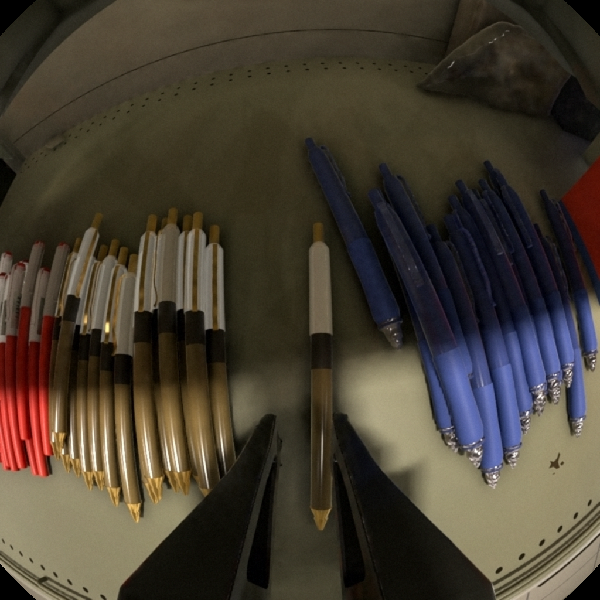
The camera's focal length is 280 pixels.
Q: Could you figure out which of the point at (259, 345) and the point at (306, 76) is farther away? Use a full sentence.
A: When the point at (259, 345) and the point at (306, 76) are compared by camera distance, the farther is the point at (306, 76).
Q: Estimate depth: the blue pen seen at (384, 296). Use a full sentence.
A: The camera sees the blue pen seen at (384, 296) at a depth of 11.7 centimeters.
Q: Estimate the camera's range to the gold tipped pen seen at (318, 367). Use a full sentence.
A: The gold tipped pen seen at (318, 367) sits 11.0 centimeters from the camera.
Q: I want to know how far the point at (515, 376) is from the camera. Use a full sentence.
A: In camera coordinates, the point at (515, 376) has a depth of 10.3 centimeters.
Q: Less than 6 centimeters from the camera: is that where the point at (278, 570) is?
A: no
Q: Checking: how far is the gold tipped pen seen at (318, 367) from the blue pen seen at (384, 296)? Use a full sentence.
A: The vector from the gold tipped pen seen at (318, 367) to the blue pen seen at (384, 296) has a length of 4.2 centimeters.
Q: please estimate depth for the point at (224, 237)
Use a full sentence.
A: The depth at the point at (224, 237) is 14.4 centimeters.
